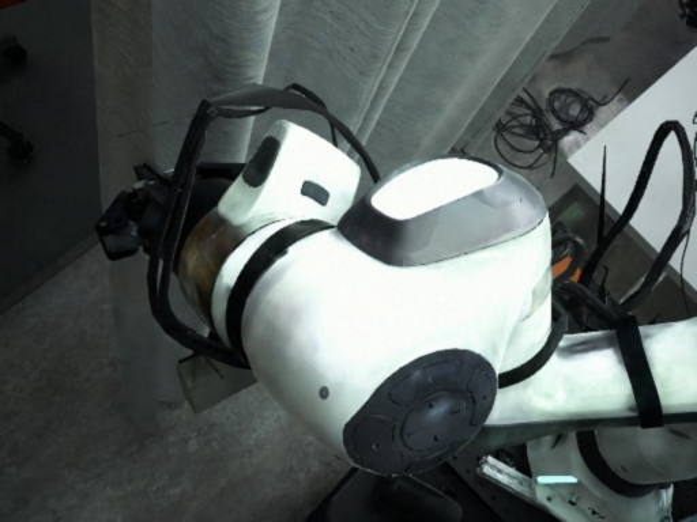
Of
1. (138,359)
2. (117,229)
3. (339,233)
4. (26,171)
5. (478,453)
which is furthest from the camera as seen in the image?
(26,171)

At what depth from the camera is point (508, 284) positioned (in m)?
0.30

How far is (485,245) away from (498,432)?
12.9cm

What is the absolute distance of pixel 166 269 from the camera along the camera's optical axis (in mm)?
335

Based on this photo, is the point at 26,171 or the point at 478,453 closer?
the point at 478,453

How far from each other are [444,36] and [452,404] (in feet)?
2.57

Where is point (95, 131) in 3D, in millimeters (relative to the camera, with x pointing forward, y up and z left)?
(1918, 388, 754)

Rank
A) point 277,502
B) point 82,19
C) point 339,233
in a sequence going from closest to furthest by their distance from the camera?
point 339,233, point 277,502, point 82,19

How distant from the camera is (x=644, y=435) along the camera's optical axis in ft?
2.35

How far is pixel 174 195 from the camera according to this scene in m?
0.33

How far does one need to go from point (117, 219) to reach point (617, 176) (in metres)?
1.20

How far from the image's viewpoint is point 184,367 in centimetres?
41.6

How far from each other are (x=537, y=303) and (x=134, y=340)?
83.7 cm

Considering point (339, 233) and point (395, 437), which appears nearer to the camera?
point (395, 437)

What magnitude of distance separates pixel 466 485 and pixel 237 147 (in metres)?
0.61

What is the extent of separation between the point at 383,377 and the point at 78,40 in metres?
2.11

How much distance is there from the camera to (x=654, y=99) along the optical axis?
4.931 ft

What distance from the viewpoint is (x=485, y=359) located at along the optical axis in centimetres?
27.6

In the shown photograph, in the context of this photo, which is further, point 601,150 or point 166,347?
point 601,150

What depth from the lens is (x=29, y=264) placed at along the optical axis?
1.72m

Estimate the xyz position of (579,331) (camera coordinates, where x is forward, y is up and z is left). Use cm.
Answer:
(106.7, -11.6, -38.3)

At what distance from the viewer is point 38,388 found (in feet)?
5.26

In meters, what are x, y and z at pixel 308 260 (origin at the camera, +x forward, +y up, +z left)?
(0.308, 0.000, 0.019)
